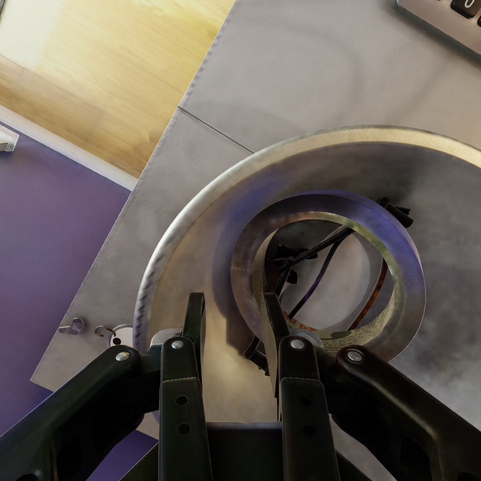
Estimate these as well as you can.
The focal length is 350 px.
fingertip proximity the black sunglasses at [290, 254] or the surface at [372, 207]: The black sunglasses at [290, 254].
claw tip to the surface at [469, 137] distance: 7in.
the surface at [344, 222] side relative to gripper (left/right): Right.
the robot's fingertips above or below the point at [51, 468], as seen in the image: Above.
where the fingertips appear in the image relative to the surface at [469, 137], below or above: Below.
